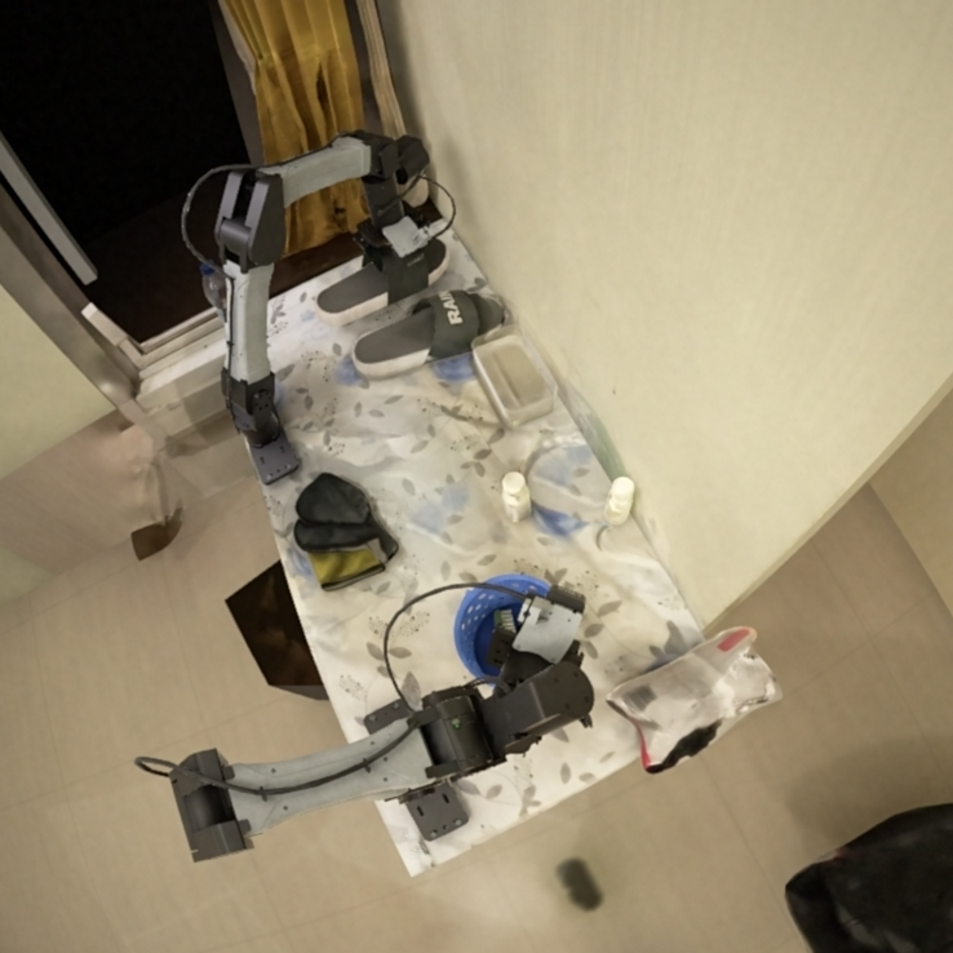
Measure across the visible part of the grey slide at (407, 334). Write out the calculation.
True size ≈ 28.3 cm
Edge pixels: (352, 351), (504, 307)
Size in pixels = √((504 − 352)² + (351 − 307)²) = 158 px
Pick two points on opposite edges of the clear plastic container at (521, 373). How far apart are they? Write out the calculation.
True size ≈ 10.3 cm
Edge pixels: (488, 388), (543, 360)
Size in pixels = √((543 − 488)² + (388 − 360)²) = 62 px
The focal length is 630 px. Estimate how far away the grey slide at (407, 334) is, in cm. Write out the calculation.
Depth = focal length × true size ÷ size in pixels = 630 × 28.3 ÷ 158 = 112.8 cm
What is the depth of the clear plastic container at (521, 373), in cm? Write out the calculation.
Depth = focal length × true size ÷ size in pixels = 630 × 10.3 ÷ 62 = 104.7 cm
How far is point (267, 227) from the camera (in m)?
0.737
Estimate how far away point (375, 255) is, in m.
1.011
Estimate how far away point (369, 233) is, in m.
0.995
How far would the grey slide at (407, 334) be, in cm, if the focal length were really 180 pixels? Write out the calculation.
Depth = focal length × true size ÷ size in pixels = 180 × 28.3 ÷ 158 = 32.2 cm
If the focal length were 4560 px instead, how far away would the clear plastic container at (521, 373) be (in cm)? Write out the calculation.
Depth = focal length × true size ÷ size in pixels = 4560 × 10.3 ÷ 62 = 757.5 cm
